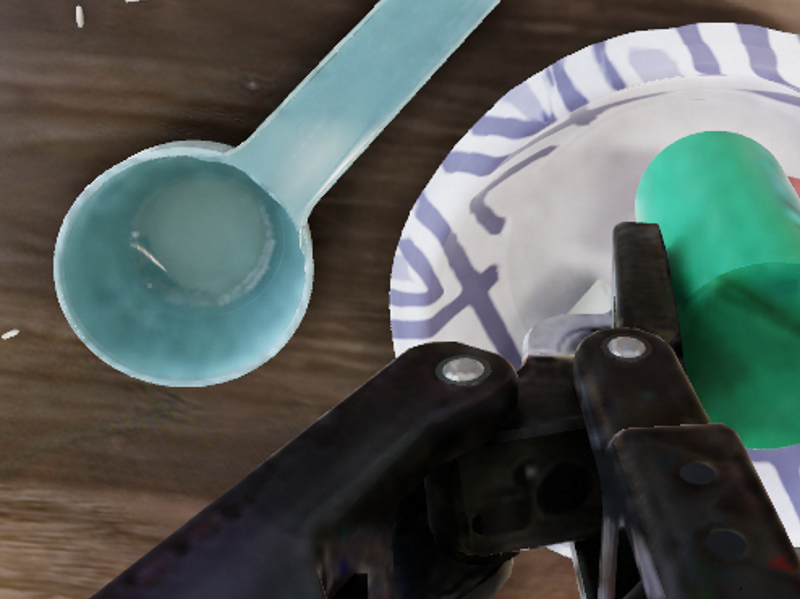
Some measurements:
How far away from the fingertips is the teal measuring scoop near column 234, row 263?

Roughly 17.5 centimeters.

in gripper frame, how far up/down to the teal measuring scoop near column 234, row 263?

Down: 4.9 centimeters.

